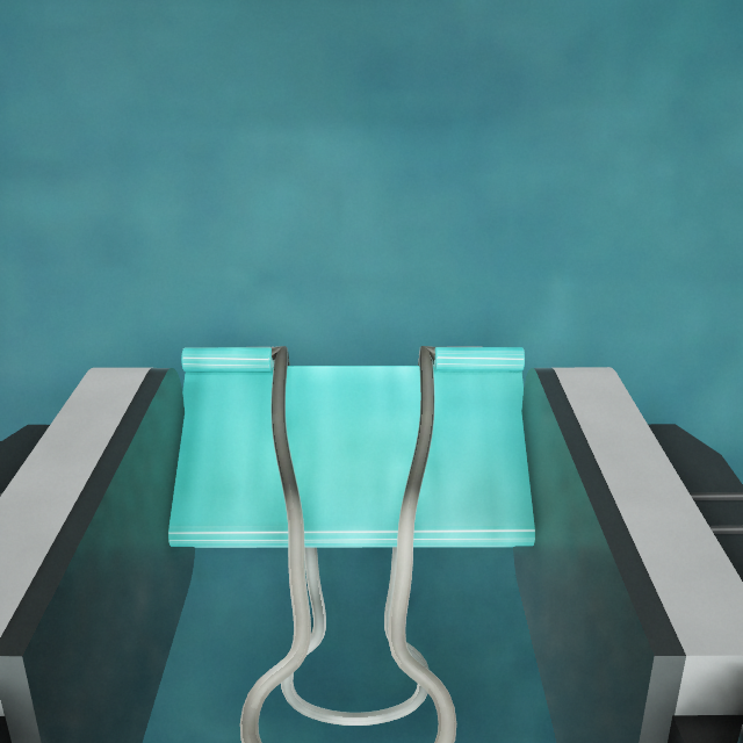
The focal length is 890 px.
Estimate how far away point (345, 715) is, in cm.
9.1
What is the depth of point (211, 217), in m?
0.121
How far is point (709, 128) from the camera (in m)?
0.119
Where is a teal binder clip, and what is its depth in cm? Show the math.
Pixel: (265, 487)
Edges: (169, 544), (533, 544)
Size in pixels = 533 - 169 = 364 px
Real size ≈ 3.1 cm
Depth = focal length × real size / size in pixels = 890 × 3.1 / 364 = 7.6 cm
